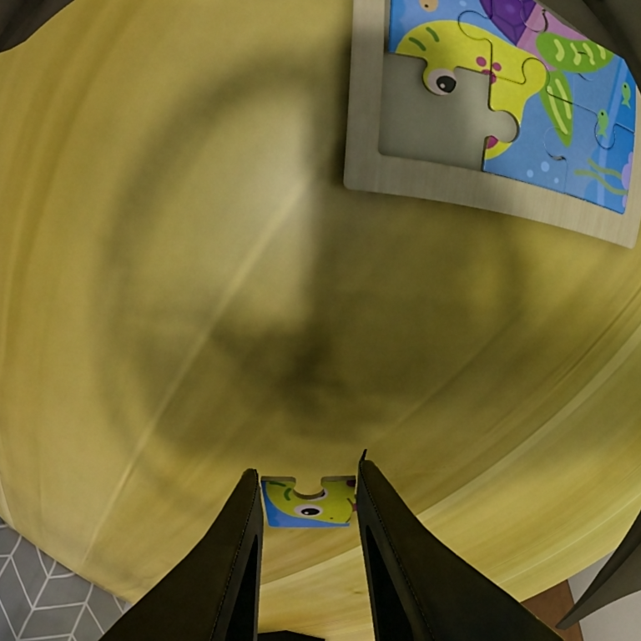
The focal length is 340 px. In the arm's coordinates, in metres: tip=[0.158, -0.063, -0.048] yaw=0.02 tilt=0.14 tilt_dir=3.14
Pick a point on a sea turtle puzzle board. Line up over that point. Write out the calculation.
Sea turtle puzzle board: pixel (396, 139)
Where the gripper would land: (319, 404)
Error right in the picture ≈ 0.023 m
Error up in the picture ≈ 0.093 m
Picture right, in the arm's axes = (cos(yaw), sin(yaw)) = (cos(0.02), sin(0.02)) = (1.000, 0.020)
Picture up, in the arm's axes = (-sin(yaw), cos(yaw)) = (-0.020, 1.000)
Move = error right · picture right + error up · picture up = 0.023 · (1.000, 0.020) + 0.093 · (-0.020, 1.000) = (0.021, 0.093) m
New position = tip + move = (0.158, -0.063) + (0.021, 0.093) = (0.179, 0.030) m
Length of the move = √(0.021² + 0.093²) = 0.095 m
Lined up before moving (within 0.02 m)? 0.095 ≥ 0.02, so no
